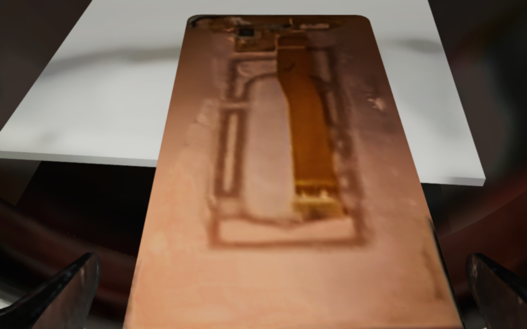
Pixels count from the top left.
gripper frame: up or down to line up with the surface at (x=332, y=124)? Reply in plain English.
For pointing at the surface at (x=332, y=124), the required vertical shift in the gripper frame is up.

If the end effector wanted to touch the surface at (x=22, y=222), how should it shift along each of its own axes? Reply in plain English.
You'd move 8.0 cm left, 1.2 cm down and 3.4 cm forward.

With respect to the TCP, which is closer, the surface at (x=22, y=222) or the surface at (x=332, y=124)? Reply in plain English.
That's the surface at (x=332, y=124).

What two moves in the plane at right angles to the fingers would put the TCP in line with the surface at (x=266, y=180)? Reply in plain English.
Shift it 0.4 cm left and 0.9 cm up.

